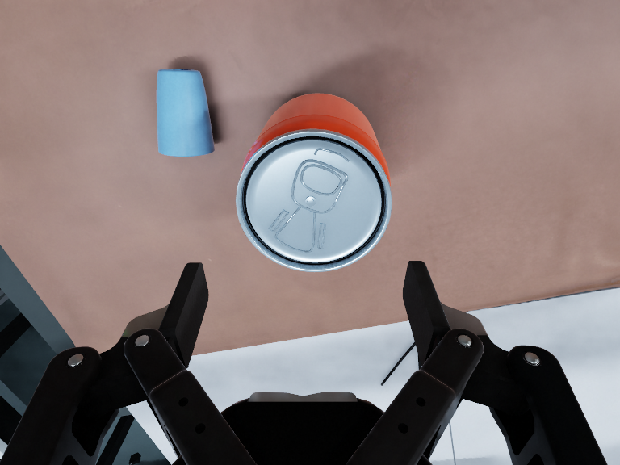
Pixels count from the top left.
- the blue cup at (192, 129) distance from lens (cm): 51
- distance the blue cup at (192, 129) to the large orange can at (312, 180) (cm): 22
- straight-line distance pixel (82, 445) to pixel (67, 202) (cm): 65
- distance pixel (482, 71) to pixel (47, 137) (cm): 66
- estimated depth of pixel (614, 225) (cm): 62
